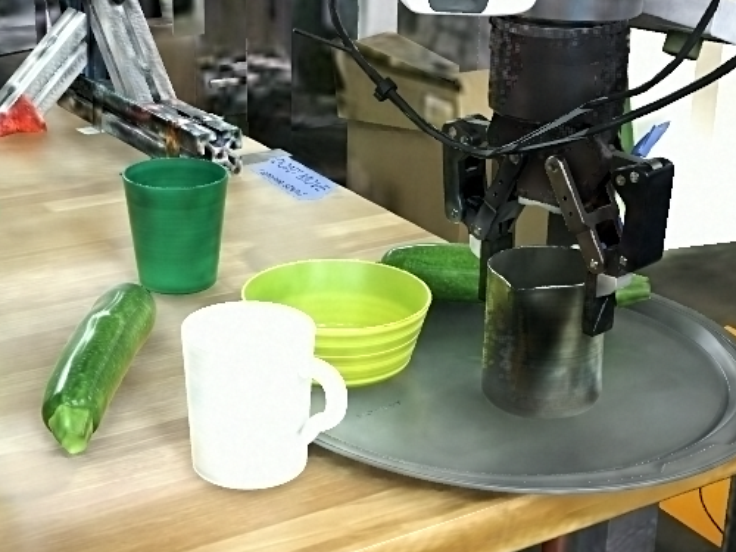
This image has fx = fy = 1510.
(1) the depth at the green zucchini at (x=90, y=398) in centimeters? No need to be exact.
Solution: I'd say 86 centimetres.
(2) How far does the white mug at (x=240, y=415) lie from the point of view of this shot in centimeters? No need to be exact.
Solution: I'd estimate 80 centimetres.
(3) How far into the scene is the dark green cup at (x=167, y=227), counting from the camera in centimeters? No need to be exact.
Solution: I'd estimate 105 centimetres.
